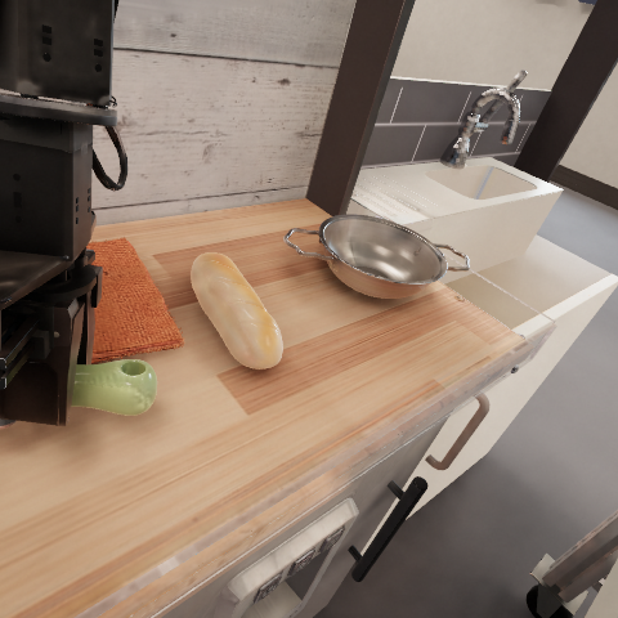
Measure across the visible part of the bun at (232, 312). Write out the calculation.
True span ≈ 3.0 cm
Opposite edges: (214, 325), (258, 296)
Apparent span = sqrt((258 - 214)^2 + (325 - 296)^2) = 53 px
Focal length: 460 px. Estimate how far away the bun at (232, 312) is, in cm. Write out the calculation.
Distance from the camera = focal length * true span / apparent span = 460 * 3.0 / 53 = 26.0 cm
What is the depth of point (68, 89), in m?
0.133
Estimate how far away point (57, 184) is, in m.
0.138
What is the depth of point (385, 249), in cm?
37.7
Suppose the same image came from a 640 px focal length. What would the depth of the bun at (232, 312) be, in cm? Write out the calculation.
Distance from the camera = focal length * true span / apparent span = 640 * 3.0 / 53 = 36.2 cm
